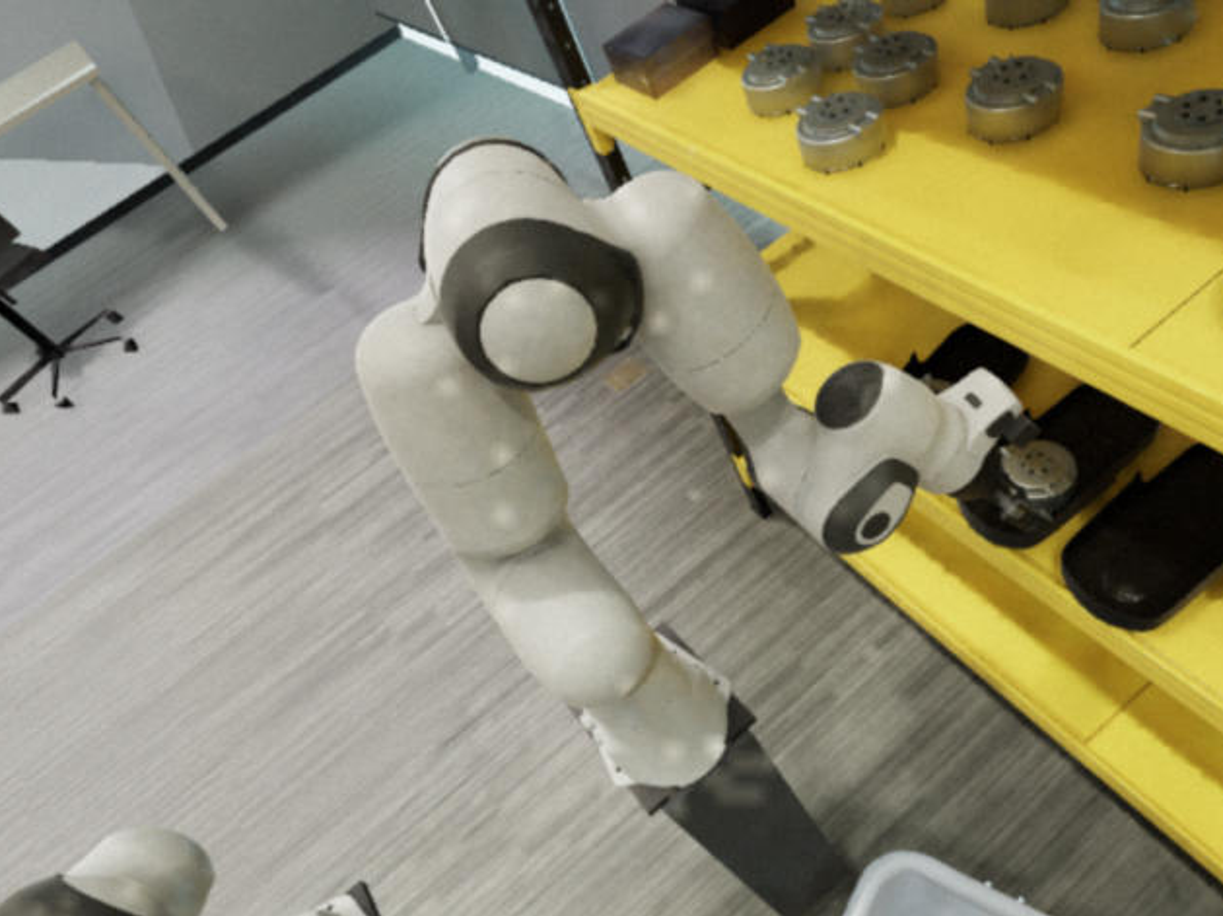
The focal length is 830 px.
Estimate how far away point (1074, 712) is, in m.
1.326
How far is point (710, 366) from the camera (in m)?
0.602
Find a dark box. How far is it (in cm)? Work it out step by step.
Position in the image: (662, 57)
Edges: (616, 80), (709, 19)
Apparent size = √((709 − 616)² + (80 − 19)²) = 111 px
Physical size ≈ 15.5 cm
Depth = focal length × physical size / apparent size = 830 × 15.5 / 111 = 115.9 cm
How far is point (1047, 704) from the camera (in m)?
1.345
